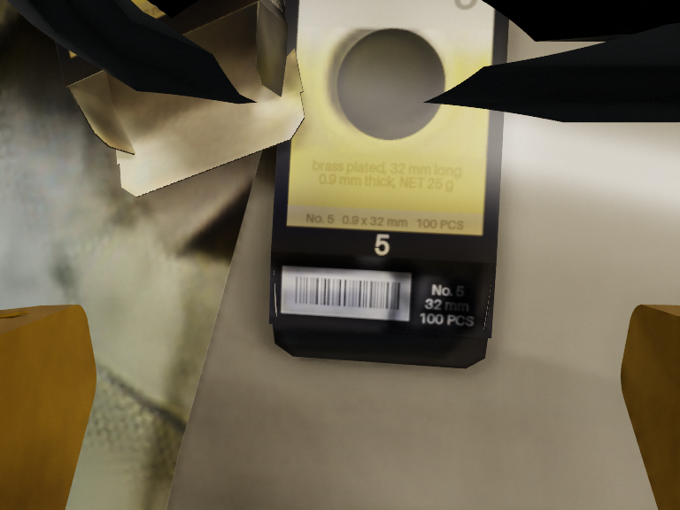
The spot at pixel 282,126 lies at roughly 15.5 centimeters from the camera.
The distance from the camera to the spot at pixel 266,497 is 17.6 centimeters.
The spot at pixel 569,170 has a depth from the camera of 16.9 centimeters.
